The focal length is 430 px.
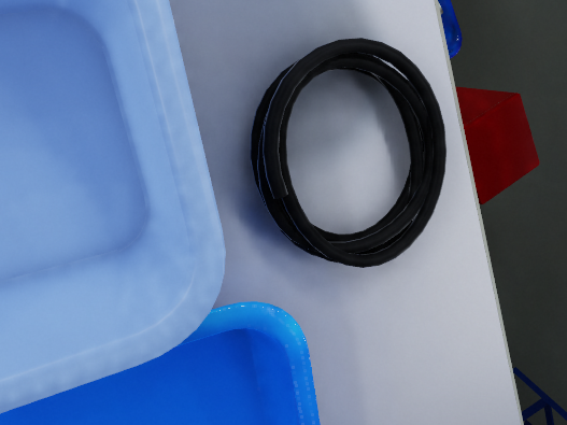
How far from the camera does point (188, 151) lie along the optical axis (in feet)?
0.37

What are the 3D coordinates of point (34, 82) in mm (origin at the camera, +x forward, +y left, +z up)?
(146, 84, 44)

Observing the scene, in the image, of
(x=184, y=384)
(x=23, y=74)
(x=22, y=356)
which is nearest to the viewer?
(x=22, y=356)

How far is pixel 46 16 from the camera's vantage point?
0.14 metres

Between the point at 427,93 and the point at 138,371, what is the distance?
0.546 ft

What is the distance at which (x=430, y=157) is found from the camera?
18.8 centimetres

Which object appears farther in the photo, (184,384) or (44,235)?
(184,384)

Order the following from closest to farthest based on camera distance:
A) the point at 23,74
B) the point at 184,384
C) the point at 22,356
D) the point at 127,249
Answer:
1. the point at 22,356
2. the point at 23,74
3. the point at 127,249
4. the point at 184,384

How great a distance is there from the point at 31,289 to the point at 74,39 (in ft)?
0.29

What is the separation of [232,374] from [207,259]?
0.309 feet

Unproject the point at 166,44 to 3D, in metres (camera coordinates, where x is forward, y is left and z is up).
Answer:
(0.106, 0.029, 0.042)

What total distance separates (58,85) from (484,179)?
45.26 inches

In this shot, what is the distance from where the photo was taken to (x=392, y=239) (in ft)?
0.64

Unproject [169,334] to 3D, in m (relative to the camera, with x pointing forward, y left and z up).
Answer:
(0.123, 0.032, -0.034)

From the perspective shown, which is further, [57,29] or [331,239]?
[331,239]

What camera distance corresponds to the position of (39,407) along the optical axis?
6.70 inches

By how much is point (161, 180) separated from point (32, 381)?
0.208 feet

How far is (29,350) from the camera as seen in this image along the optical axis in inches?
4.78

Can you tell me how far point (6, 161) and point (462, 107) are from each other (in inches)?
48.29

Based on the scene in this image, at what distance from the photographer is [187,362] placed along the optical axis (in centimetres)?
18.6

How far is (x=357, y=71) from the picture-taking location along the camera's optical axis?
0.598 ft

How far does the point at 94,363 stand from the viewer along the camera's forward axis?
0.387 feet

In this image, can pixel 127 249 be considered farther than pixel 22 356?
Yes
